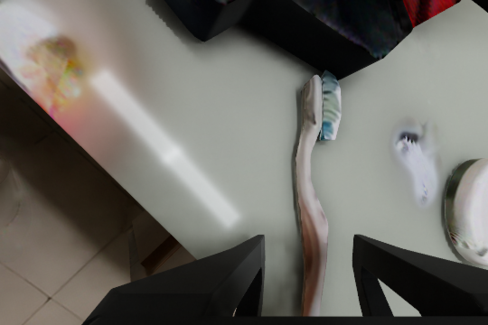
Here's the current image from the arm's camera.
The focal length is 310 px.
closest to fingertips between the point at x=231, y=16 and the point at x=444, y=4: The point at x=231, y=16.
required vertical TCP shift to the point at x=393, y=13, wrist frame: Up: 9 cm.
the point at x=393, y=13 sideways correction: Right: 4 cm.
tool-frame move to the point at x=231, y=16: Left: 3 cm; up: 9 cm; forward: 2 cm.
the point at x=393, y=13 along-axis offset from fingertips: 4 cm.
